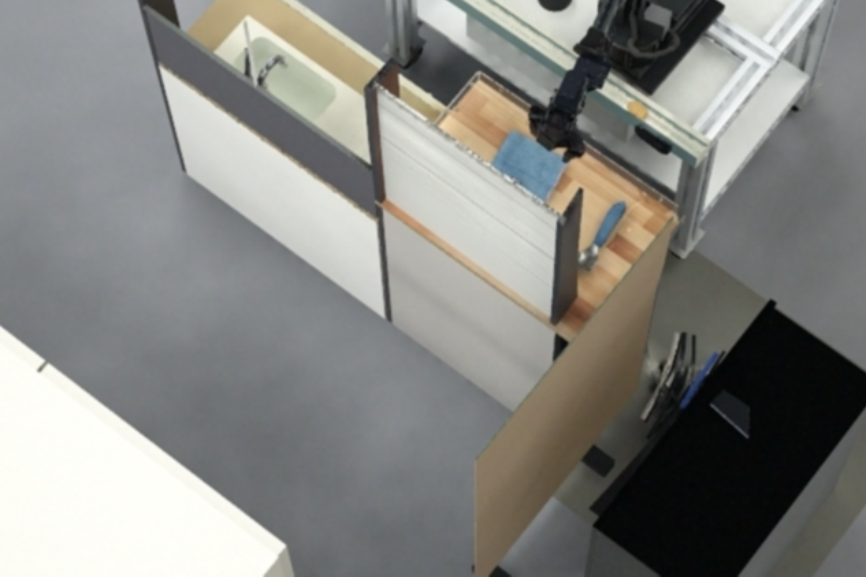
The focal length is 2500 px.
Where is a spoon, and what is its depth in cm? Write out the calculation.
Pixel: (614, 215)
Opposite edges: (580, 270), (625, 203)
Apparent size = √((625 − 580)² + (270 − 203)²) = 81 px
Physical size ≈ 12.7 cm
Distance from the camera = focal length × physical size ÷ apparent size = 2500 × 12.7 ÷ 81 = 392.0 cm
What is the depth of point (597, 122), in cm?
419.2
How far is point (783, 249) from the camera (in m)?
4.31
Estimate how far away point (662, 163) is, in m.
4.18
